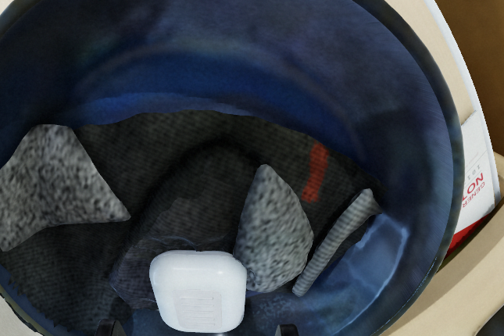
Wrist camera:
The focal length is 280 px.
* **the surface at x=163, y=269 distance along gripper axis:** 1.9 centimetres
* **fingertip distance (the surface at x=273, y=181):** 6.7 centimetres
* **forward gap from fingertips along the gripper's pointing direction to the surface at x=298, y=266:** 2.3 centimetres
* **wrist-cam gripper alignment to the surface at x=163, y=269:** 1.6 centimetres to the left, 1.6 centimetres up
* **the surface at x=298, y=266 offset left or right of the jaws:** 4.3 centimetres to the right
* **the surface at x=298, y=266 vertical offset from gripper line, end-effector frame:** 1.3 centimetres up
